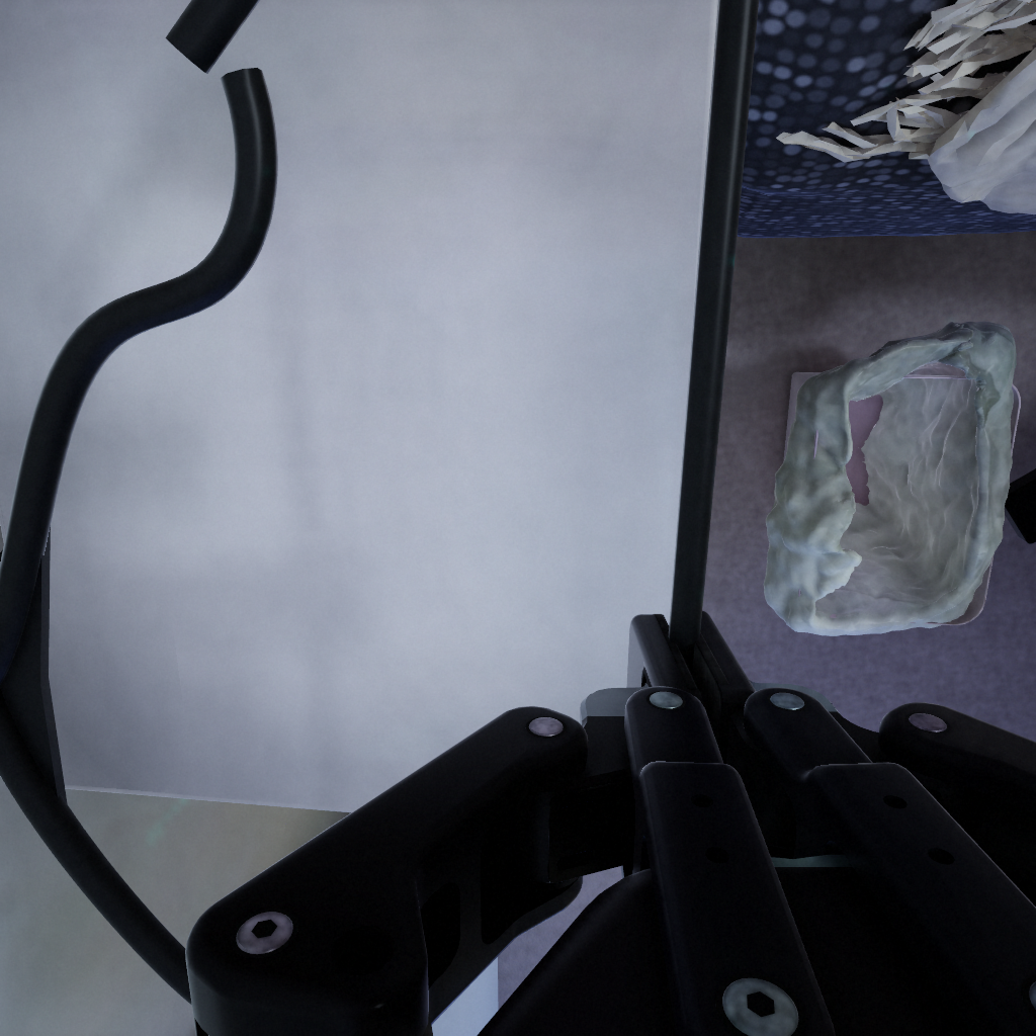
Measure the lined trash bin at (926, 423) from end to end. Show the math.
True span ≈ 27.5 cm
Edge pixels: (869, 634), (910, 338)
Span in pixels = √((910 - 869)² + (634 - 338)²) = 299 px
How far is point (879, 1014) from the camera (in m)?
0.072
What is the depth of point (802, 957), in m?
0.070
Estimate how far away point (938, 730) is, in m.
0.113
